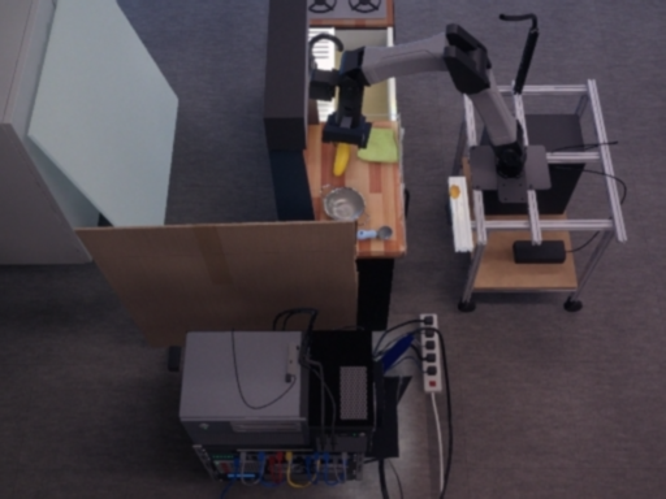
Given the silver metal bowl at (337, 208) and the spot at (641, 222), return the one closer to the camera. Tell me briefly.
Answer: That would be the silver metal bowl at (337, 208).
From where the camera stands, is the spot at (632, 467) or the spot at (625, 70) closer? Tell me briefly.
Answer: The spot at (632, 467), I think.
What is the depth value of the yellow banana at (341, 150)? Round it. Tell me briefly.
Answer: That's 2.0 m.
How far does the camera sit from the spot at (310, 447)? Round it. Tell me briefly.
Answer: Roughly 1.9 m from the viewpoint.
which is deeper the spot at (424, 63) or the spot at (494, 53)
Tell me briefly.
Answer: The spot at (494, 53) is the farther one.
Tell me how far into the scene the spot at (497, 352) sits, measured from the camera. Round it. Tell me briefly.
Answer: Depth: 2.3 m.
